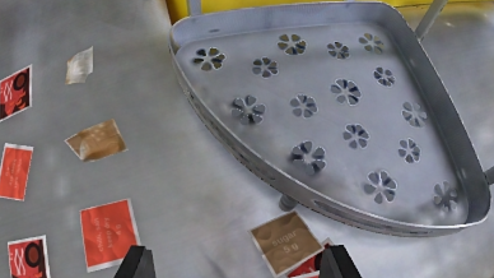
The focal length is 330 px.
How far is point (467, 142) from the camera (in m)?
0.225
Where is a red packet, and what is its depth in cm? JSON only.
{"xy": [13, 154], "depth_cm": 27.8}
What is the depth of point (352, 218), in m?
0.228
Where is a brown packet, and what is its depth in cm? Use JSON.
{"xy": [290, 242], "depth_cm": 24.9}
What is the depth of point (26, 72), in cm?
31.7
